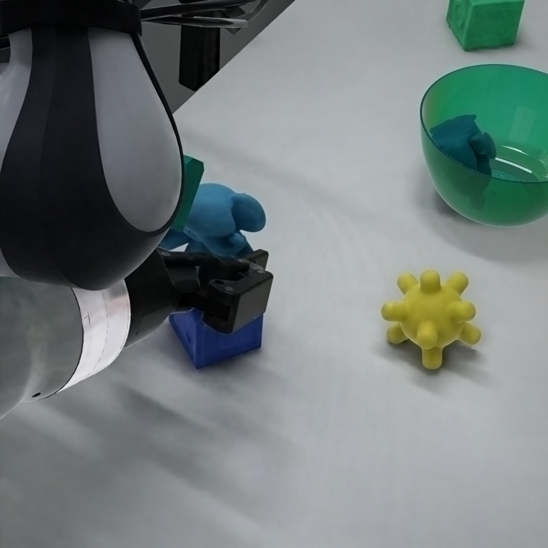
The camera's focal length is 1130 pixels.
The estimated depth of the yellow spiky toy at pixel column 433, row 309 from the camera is 820 millimetres.
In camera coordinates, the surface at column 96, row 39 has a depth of 465 millimetres.
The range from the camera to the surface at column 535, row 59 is 1122 millimetres.
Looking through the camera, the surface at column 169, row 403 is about 816 millimetres away.
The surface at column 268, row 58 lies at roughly 1101 millimetres from the camera.
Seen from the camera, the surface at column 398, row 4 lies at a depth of 1175 millimetres.
